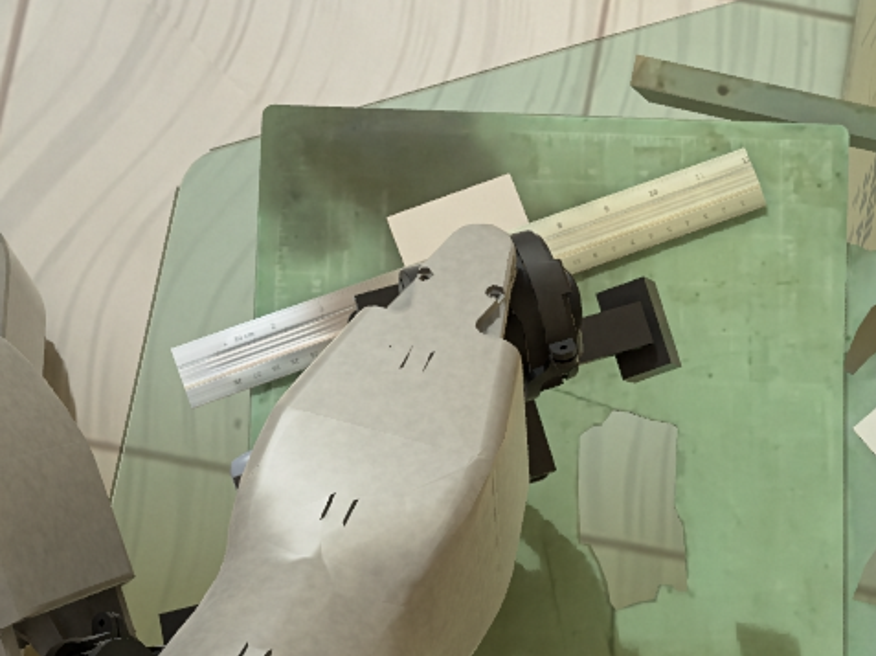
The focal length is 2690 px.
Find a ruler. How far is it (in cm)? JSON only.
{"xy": [590, 245], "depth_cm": 134.9}
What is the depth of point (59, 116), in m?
2.10
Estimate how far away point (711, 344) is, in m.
1.35
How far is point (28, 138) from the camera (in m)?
2.10
